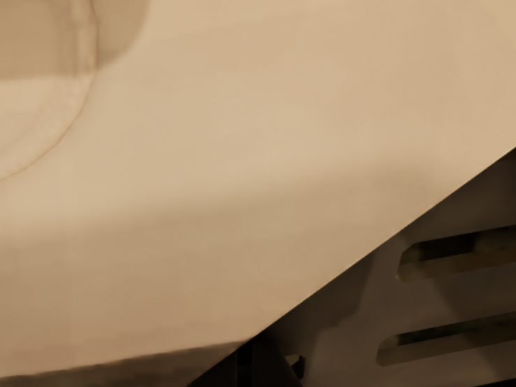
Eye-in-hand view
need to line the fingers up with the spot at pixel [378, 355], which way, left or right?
Right!

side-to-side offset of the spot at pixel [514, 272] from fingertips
Best guess: 4 cm to the right.

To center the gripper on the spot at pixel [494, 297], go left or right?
Easy: right.

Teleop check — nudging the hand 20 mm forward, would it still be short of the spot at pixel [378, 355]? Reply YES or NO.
NO

